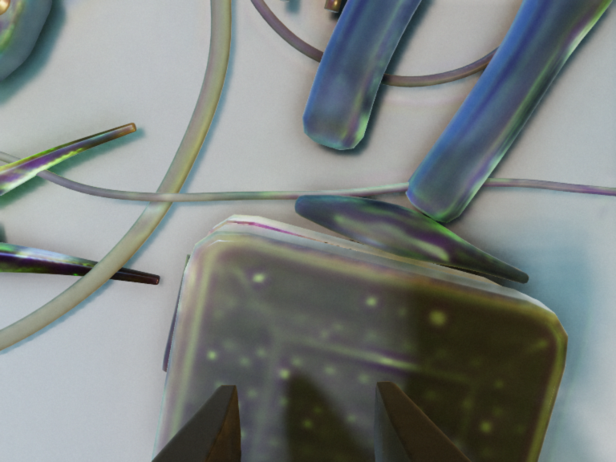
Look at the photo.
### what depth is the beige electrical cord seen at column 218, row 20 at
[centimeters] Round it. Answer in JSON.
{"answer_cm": 16}

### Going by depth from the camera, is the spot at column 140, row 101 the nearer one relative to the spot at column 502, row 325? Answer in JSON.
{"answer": false}

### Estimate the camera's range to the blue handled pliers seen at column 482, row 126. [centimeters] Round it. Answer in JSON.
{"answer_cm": 16}

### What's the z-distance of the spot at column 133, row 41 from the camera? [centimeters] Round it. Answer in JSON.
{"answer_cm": 17}

